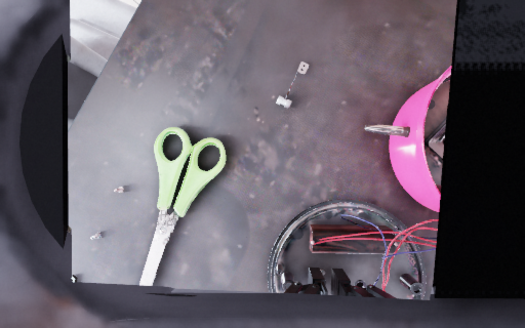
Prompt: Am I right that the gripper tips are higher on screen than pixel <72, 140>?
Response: No

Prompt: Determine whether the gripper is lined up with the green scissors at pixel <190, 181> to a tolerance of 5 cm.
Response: No

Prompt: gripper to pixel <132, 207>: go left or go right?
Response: Left

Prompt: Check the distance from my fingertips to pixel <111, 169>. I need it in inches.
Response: 7.3 in

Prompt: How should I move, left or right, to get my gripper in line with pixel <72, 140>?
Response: Left

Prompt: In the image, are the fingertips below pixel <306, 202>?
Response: Yes

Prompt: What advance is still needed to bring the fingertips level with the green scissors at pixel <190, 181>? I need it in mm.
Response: 8 mm

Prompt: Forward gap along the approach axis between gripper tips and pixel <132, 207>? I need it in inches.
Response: 0.6 in

